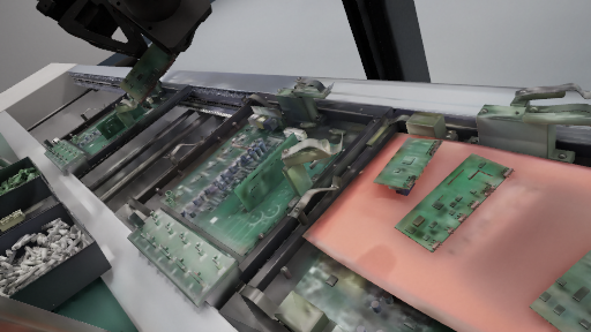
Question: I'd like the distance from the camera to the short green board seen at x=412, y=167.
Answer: 318mm

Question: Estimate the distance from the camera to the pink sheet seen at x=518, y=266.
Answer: 249mm

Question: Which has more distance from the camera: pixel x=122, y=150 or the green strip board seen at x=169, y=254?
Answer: pixel x=122, y=150

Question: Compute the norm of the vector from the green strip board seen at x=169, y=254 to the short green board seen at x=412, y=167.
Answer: 243mm

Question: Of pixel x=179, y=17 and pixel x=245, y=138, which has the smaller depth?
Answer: pixel x=179, y=17

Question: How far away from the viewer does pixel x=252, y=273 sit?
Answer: 349mm

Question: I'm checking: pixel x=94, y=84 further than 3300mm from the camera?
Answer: no

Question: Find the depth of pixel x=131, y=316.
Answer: 356mm

